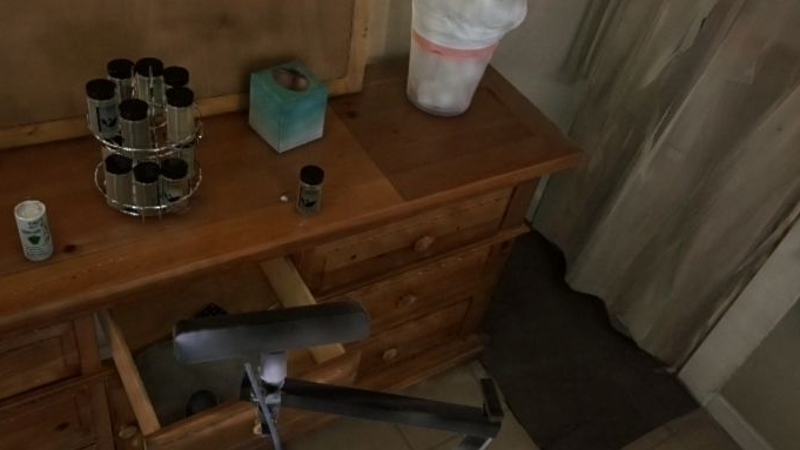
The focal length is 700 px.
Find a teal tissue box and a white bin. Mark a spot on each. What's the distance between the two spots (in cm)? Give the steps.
Teal tissue box: at (284, 95), depth ≈ 137.6 cm
White bin: at (476, 14), depth ≈ 144.6 cm
Gap across the image ≈ 41.9 cm
Depth gap = 144.6 − 137.6 = 7.0 cm
Distance = √(gap across the image² + depth gap²) = √(41.9² + 7.0²) = 42.5 cm
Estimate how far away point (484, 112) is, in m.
1.719
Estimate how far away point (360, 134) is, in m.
1.549
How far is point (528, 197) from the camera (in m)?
1.776
